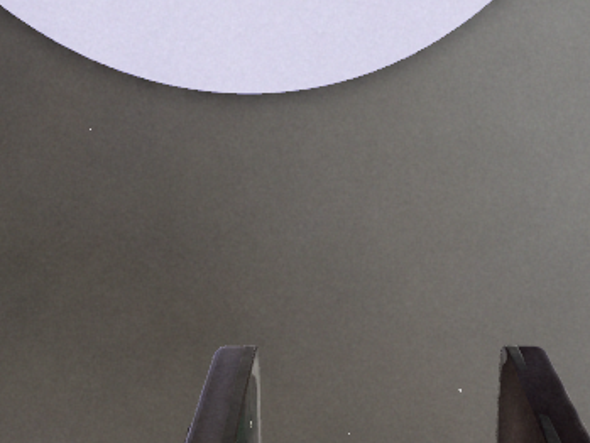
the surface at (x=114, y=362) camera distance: 0.38 meters
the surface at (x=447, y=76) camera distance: 0.34 meters
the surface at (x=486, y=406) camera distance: 0.40 meters
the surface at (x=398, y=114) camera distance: 0.34 meters
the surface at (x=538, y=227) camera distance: 0.36 meters
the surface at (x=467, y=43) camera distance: 0.33 meters
